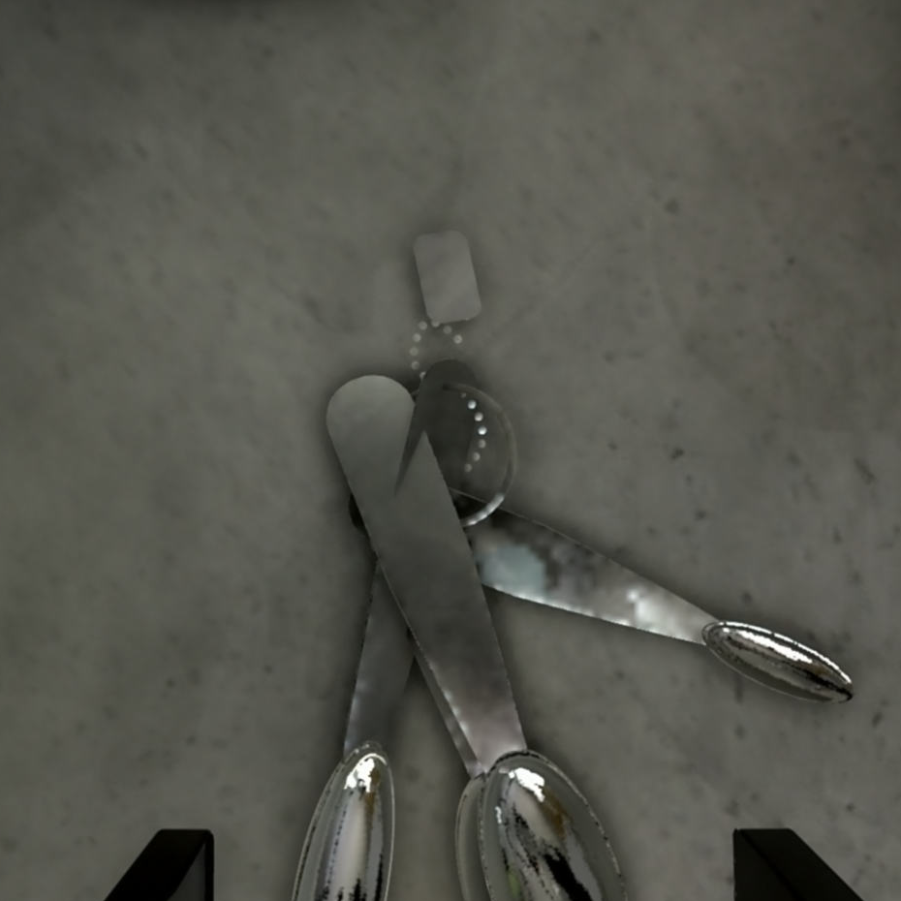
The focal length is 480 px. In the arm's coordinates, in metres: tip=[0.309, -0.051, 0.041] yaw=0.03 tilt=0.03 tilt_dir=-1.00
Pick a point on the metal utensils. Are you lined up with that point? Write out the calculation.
Metal utensils: pixel (538, 882)
Where the gripper would land: (460, 754)
Offset right in the image: about 0.016 m
Offset up in the image: about -0.025 m
Image right, in the arm's axes = (cos(yaw), sin(yaw)) = (cos(0.03), sin(0.03)) = (1.000, 0.030)
Image up, in the arm's axes = (-sin(yaw), cos(yaw)) = (-0.030, 1.000)
Move = offset right * image right + offset up * image up = 0.016 * (1.000, 0.030) + (-0.025) * (-0.030, 1.000) = (0.017, -0.025) m
Target = tip + move = (0.309, -0.051) + (0.017, -0.025) = (0.326, -0.076) m
Length of the move = sqrt(0.017^2 + (-0.025)^2) = 0.030 m
Lined up (within 0.02 m)? 0.030 >= 0.02, so no
